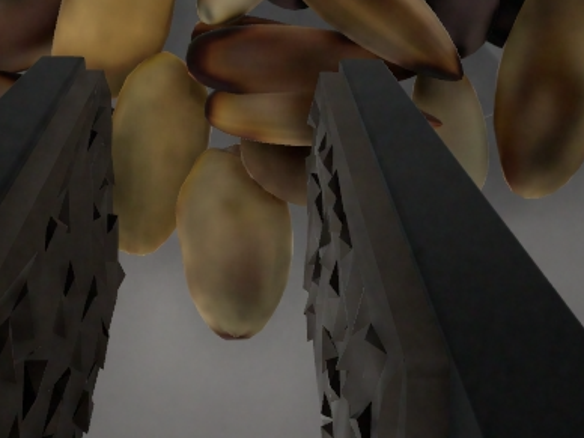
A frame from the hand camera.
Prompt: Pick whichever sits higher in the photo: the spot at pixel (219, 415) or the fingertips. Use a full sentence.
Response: The fingertips are higher in the photo.

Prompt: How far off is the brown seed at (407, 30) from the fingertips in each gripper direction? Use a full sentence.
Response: The end effector reaches the brown seed at (407, 30) with its fingertips after moving 2.1 cm to the right, 1.3 cm up and 1.1 cm forward.

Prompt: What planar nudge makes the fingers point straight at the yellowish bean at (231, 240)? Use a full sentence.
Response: For a straight-on approach to the yellowish bean at (231, 240), shift the end effector 0.2 cm to the right and 1.0 cm down.

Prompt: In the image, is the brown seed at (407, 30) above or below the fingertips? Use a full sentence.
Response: The brown seed at (407, 30) appears above the fingertips in the image.

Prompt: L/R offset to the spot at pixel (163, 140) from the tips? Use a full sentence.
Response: The off-center distance of the spot at pixel (163, 140) from the gripper centerline is 0.6 cm to the left.

